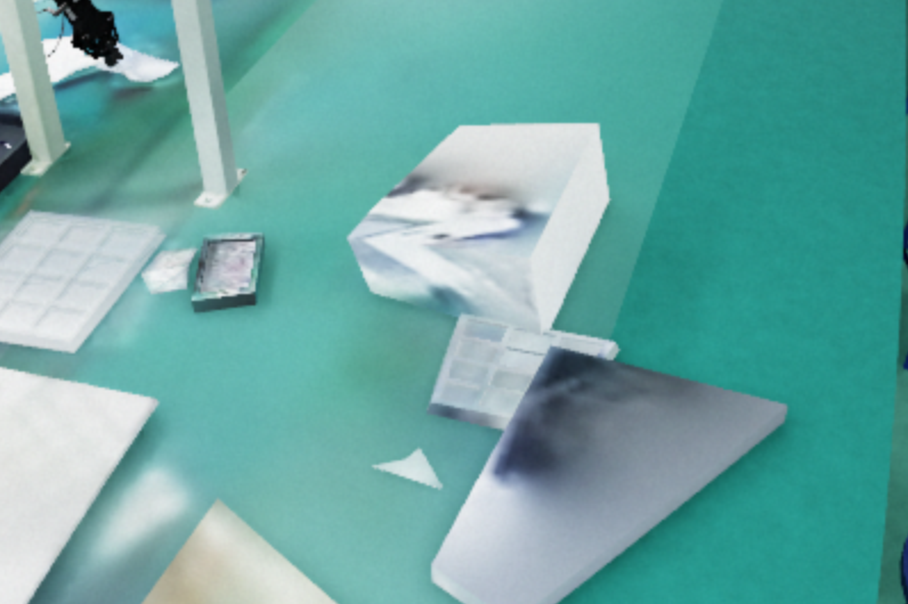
The large white block located at column 530, row 188: how wide (feet)? Answer: around 0.8 ft
